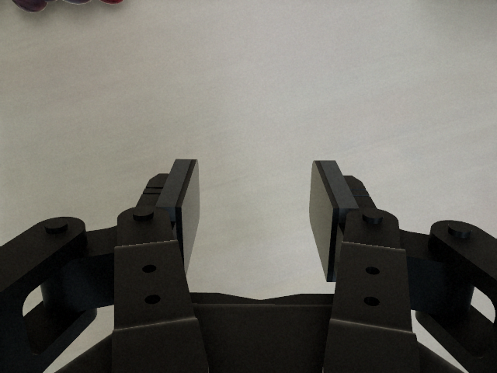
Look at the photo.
How far to go forward till I'm level with the surface at (x=479, y=15) (cm)? Answer in JSON.
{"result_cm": 14.6}

How far to go forward till I'm level with the surface at (x=208, y=284) (cm)? Answer in JSON.
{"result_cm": 12.4}

How far to go forward till I'm level with the surface at (x=411, y=223) (cm)? Answer in JSON.
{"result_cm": 13.9}

Tell me if the tool tip is pointed at the surface at (x=208, y=284) with no more than 5.1 cm of miss. Answer in JSON.
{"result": false}

Determine the vertical component, in the gripper camera image, of the surface at (x=411, y=223)'s offset from the gripper's pointing line. In cm, please. Answer in JSON. Positive means down.
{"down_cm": 8.5}

I need to line up with the surface at (x=411, y=223). How far sideways (cm)? Answer in JSON. Use signs: + is left.
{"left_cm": -10.2}

What move in the plane normal to the approach direction makes the tool tip face the surface at (x=479, y=15) head-on (cm)? Answer in JSON. Use signs: + is left and down.
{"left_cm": -12.5, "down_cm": -4.1}

